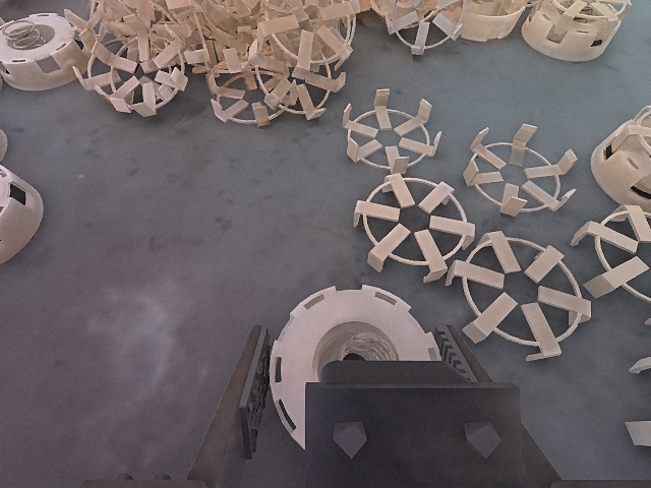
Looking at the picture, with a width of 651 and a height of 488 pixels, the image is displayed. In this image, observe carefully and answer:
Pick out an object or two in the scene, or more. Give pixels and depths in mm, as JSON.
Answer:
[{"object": "cream star insert", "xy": [362, 206], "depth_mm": 183}, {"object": "heaped star insert", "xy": [132, 85], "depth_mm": 232}]

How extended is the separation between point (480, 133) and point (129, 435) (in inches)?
9.52

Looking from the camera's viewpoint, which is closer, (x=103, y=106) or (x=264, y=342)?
(x=264, y=342)

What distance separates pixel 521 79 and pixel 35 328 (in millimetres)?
346

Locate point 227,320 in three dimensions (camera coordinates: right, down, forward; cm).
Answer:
(-4.8, 3.8, 16.8)

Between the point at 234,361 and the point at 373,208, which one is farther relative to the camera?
the point at 373,208

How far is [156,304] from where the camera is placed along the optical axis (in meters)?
0.172

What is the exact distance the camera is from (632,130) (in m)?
0.192

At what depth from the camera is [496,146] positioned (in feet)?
0.737

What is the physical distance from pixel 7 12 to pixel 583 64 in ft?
1.599

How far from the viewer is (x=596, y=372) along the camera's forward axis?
15.7 cm

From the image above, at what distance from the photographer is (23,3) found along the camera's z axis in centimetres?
30.7

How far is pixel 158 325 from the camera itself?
166 mm

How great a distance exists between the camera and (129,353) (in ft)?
0.525

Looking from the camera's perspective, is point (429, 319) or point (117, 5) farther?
point (117, 5)

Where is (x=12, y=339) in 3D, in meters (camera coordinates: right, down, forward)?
(-0.150, 0.046, 0.163)

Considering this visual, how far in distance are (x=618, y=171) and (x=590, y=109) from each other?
73 mm

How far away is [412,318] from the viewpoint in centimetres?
13.3
